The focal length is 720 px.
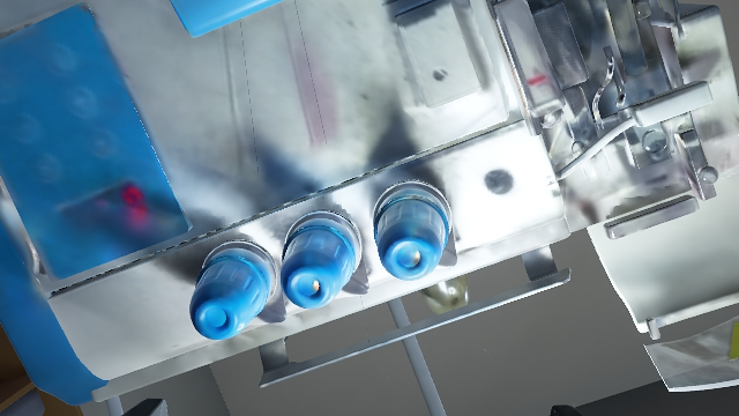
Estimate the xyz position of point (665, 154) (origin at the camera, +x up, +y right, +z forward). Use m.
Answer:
(0.017, 0.096, 0.233)

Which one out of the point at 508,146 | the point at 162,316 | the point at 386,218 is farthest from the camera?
the point at 162,316

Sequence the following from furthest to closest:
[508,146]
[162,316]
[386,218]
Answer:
[162,316], [508,146], [386,218]

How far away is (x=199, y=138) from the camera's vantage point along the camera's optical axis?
0.228 meters

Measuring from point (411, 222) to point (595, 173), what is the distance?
7.6 cm

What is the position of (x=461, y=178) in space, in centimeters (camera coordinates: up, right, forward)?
(0.9, 2.9, 23.0)

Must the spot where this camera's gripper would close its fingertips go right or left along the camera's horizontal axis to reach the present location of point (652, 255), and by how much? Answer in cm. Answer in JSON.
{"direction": "right", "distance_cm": 9.5}

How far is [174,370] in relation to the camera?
261mm

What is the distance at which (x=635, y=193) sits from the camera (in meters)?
0.239

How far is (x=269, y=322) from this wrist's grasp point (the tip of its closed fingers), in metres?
0.136

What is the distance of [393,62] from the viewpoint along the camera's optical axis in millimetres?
220

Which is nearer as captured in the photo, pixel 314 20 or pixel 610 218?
pixel 314 20

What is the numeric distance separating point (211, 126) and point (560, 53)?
113 mm

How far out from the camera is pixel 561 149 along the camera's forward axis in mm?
238

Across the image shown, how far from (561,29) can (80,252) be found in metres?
0.172

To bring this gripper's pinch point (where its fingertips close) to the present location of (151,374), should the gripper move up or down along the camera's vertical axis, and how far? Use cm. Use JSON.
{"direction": "down", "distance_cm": 2.6}

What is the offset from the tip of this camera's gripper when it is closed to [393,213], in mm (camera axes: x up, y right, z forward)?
(34, 8, 94)

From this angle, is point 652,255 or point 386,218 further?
point 652,255

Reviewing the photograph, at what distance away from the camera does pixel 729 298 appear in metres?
0.212

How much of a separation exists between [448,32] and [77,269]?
5.65 inches

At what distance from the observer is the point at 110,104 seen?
22.7 centimetres

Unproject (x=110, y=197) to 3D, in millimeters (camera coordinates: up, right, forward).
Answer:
(4, -84, 234)

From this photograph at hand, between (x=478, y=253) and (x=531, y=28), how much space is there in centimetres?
7.7

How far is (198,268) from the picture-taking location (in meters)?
0.242

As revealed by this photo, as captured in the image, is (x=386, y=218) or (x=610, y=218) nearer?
(x=386, y=218)

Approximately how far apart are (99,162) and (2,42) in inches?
1.84

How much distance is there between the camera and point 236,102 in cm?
22.5
